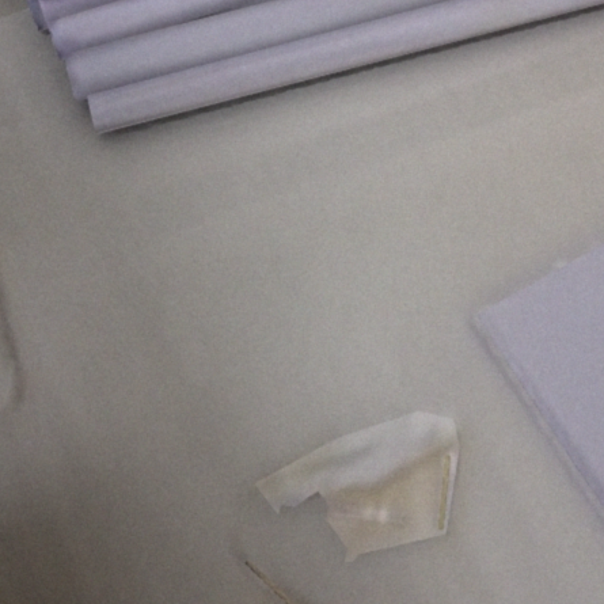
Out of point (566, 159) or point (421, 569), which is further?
point (566, 159)

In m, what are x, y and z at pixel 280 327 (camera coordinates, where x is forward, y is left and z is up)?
(0.687, 0.006, -0.007)

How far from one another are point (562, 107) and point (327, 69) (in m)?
0.07

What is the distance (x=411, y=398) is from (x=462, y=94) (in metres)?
0.09

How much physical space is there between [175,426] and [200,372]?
17mm

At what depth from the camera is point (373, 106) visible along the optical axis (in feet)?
2.35

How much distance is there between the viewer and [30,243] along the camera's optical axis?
70.4 centimetres

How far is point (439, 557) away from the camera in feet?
2.15

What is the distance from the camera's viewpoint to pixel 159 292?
69.4 centimetres

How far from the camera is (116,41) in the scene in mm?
711

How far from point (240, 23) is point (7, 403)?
0.12 metres

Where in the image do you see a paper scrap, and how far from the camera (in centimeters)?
[369, 447], 66.7 centimeters

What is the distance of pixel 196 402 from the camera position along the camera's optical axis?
679 millimetres

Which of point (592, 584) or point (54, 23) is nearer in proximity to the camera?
point (592, 584)

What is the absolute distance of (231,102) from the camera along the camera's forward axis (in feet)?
2.36

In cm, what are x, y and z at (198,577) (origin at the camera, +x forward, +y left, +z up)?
(65.7, 2.6, -7.1)

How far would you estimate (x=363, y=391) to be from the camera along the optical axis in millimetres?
677
